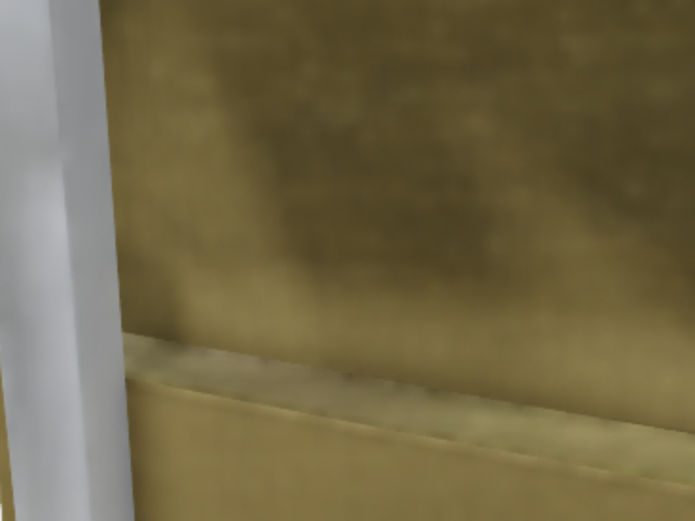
- distance camera to the spot at pixel (x=671, y=31) (metres): 0.227
- the spot at pixel (x=514, y=127) depth (from camera) (metres): 0.245
- the spot at pixel (x=150, y=366) range from camera (metres): 0.280
